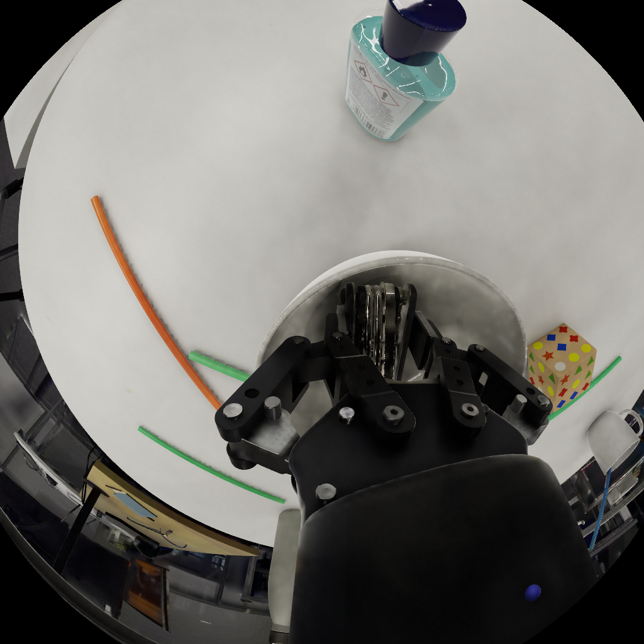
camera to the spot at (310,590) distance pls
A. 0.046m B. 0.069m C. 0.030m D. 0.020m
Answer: C.
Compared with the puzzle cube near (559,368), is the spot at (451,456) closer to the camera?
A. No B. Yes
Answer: B.
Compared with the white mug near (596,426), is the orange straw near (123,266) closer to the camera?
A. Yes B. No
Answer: A.
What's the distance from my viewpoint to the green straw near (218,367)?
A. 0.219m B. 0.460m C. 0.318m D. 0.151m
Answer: A.
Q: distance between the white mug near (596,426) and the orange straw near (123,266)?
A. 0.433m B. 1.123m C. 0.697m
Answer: C.
